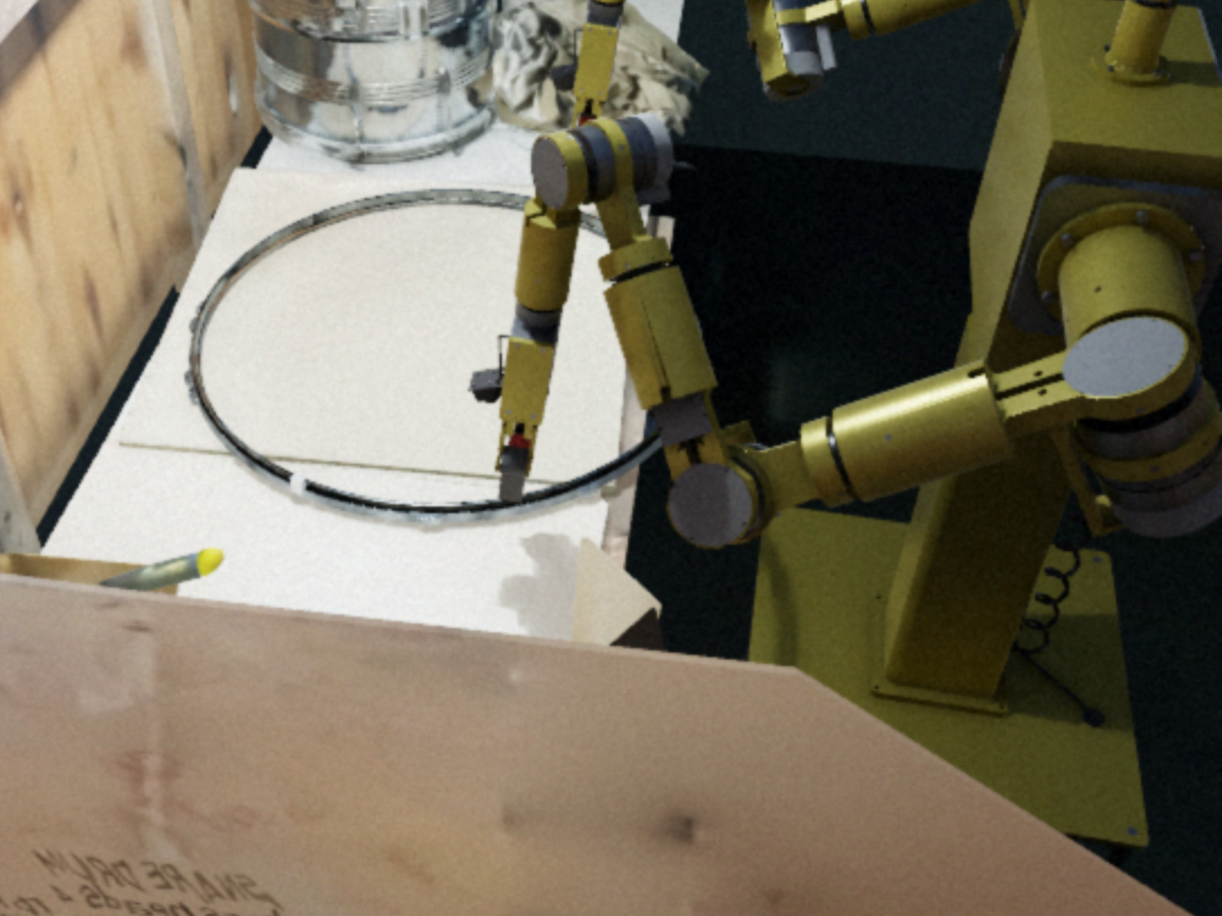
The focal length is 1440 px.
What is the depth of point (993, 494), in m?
1.651
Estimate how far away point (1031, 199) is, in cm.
132.0
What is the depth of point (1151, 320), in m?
1.115
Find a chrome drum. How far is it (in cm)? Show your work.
Position in the image: (361, 115)
Endpoints: (254, 89), (492, 60)
Span in pixels = √((492 - 254)² + (89 - 60)²) = 240 px
True span ≈ 34.8 cm
Distance = focal length · true span / span in pixels = 1440 · 34.8 / 240 = 208.8 cm
